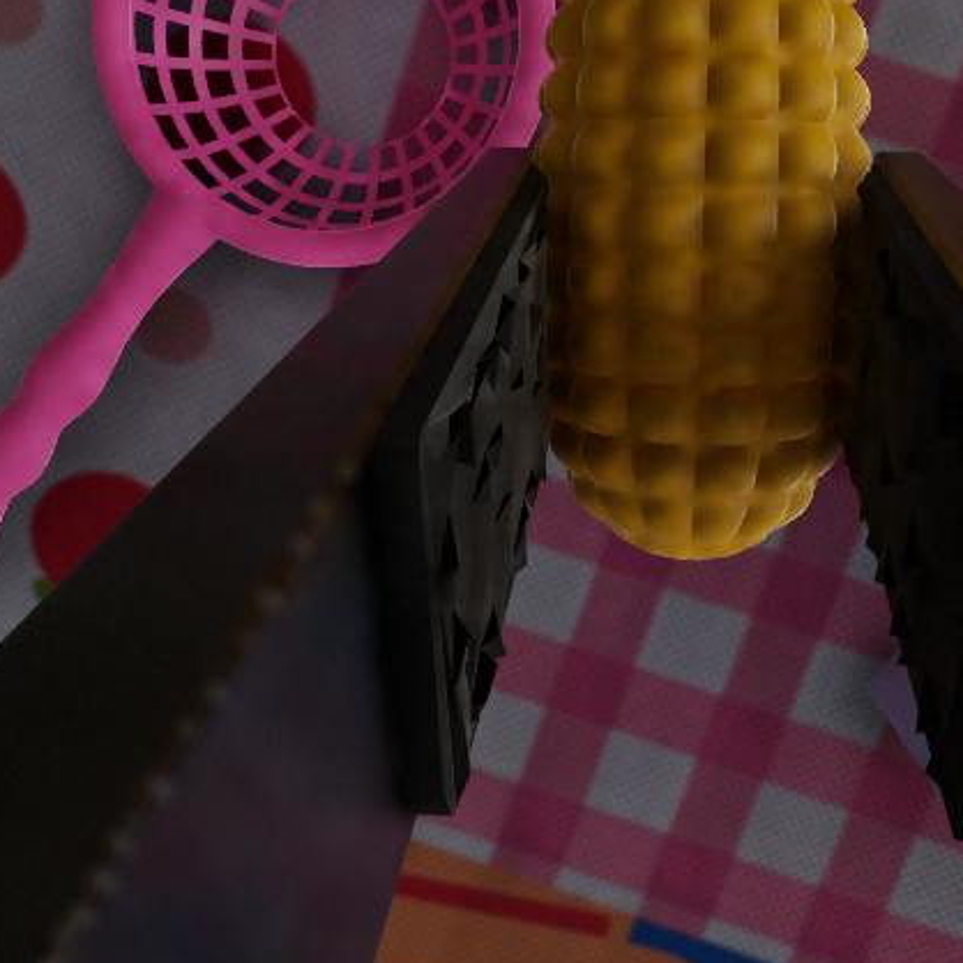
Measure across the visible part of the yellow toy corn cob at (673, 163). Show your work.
Real size ≈ 2.6 cm
Opposite edges: (534, 163), (870, 163)
Size in the image = 870 - 534 = 336 px
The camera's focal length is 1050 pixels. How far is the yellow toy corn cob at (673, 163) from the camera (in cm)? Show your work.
Depth = focal length × real size / size in the image = 1050 × 2.6 / 336 = 8.1 cm
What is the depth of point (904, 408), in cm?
6.5
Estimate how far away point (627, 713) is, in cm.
19.3
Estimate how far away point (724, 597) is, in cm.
19.0
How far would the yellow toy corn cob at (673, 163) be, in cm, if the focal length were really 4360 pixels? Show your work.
Depth = focal length × real size / size in the image = 4360 × 2.6 / 336 = 33.7 cm
